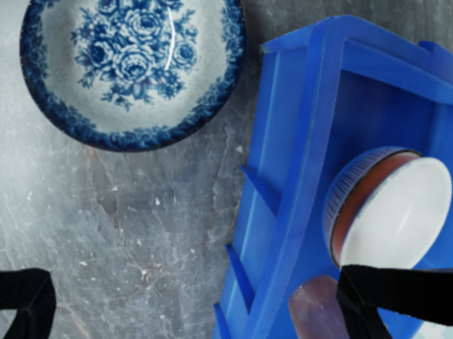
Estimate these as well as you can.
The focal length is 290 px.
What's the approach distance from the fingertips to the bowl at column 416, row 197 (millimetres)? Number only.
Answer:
126
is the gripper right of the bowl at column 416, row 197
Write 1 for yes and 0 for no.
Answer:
0
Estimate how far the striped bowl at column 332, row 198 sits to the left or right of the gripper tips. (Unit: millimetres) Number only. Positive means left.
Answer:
-98
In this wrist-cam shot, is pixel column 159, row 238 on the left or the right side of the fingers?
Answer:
left
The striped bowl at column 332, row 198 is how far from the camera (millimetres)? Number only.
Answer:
196
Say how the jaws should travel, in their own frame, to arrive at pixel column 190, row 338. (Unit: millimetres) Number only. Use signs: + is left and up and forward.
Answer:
[8, -170, 197]
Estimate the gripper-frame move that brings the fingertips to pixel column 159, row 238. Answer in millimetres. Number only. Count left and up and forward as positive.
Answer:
[32, -32, 155]
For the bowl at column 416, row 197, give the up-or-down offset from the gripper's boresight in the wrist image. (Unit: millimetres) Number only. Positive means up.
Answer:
5
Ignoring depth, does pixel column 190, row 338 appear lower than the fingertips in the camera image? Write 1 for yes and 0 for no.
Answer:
1
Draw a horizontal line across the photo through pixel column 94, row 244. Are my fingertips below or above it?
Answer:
below
